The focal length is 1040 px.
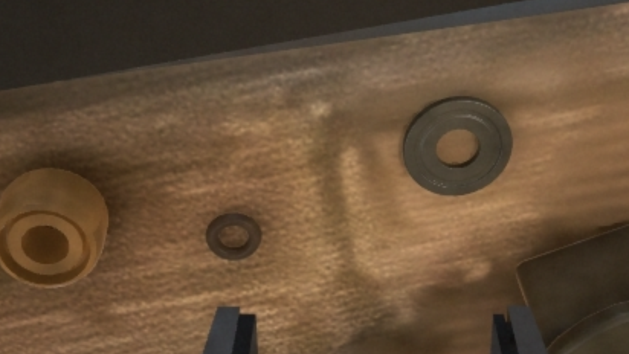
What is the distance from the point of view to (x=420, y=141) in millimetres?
261

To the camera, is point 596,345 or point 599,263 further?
point 599,263

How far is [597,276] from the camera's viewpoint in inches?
10.40

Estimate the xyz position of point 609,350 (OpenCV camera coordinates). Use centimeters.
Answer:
(6.8, 4.0, 23.6)

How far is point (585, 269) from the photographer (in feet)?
0.880

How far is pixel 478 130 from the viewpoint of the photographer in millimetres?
259

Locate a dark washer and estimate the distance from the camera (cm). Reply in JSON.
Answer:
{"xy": [463, 109], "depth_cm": 25.6}

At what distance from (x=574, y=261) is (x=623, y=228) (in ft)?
0.056

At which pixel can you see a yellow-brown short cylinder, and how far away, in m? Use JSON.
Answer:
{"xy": [66, 200], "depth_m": 0.250}

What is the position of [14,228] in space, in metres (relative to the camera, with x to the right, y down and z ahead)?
(-0.071, 0.012, 0.252)

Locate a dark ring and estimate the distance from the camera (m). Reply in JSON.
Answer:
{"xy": [252, 232], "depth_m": 0.270}

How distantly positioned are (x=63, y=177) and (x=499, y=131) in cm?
10.8

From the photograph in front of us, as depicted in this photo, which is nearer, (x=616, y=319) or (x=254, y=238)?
(x=616, y=319)

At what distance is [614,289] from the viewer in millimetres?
258

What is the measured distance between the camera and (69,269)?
259 millimetres

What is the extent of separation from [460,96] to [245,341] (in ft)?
0.331

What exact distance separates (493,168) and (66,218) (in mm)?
107

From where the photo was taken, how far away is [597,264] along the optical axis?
0.268 m

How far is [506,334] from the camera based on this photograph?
182mm
